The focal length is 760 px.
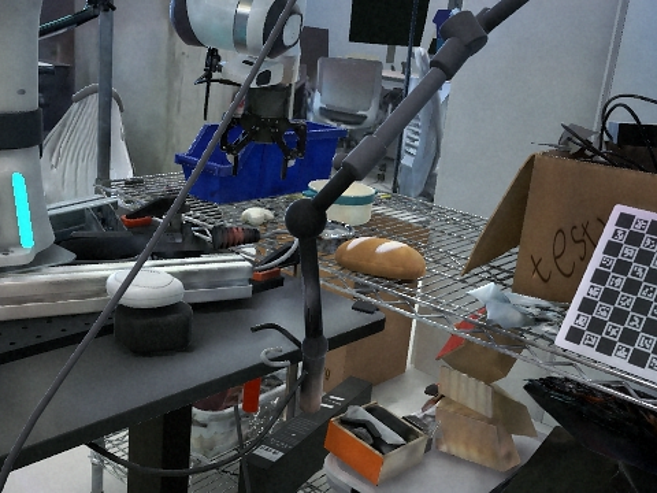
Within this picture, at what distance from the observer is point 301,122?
4.187 feet

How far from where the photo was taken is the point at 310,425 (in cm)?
161.1

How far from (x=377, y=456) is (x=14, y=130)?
0.851 metres

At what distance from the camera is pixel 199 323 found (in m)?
0.804

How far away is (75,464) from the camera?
1.804 meters

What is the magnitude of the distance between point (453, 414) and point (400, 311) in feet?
1.499

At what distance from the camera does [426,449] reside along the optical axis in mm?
1454

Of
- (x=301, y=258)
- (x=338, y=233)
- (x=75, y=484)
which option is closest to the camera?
(x=301, y=258)

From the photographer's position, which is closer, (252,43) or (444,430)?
(252,43)

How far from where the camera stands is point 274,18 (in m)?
1.069

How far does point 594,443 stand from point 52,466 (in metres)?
1.283

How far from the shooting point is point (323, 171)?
64.71 inches

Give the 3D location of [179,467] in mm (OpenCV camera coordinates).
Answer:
(-205, 306, 1049)

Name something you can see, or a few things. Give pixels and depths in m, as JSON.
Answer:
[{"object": "small open box", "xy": [389, 464], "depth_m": 1.332}, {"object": "white rounded disc", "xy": [155, 300], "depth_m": 0.710}]

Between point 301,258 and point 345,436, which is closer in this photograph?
point 301,258

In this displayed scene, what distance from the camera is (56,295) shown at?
0.761 m

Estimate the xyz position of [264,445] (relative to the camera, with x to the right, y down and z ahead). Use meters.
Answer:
(-0.128, 0.400, 1.519)

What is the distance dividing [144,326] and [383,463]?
730mm
